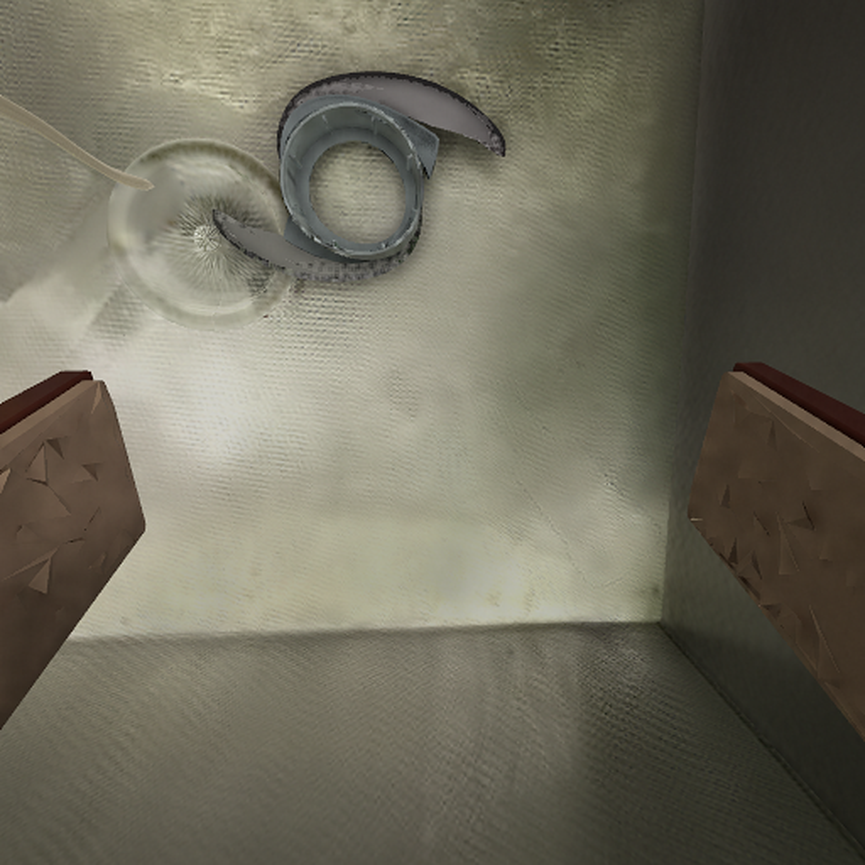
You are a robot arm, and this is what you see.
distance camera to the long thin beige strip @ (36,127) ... 174 millimeters.
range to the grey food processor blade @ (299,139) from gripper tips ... 217 millimeters.
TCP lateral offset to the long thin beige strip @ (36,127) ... Left by 122 millimeters.
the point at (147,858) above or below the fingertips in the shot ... Below.
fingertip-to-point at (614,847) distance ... 180 millimeters.
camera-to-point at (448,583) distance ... 297 millimeters.
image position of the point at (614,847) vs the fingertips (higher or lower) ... Lower.
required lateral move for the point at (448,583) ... Right.
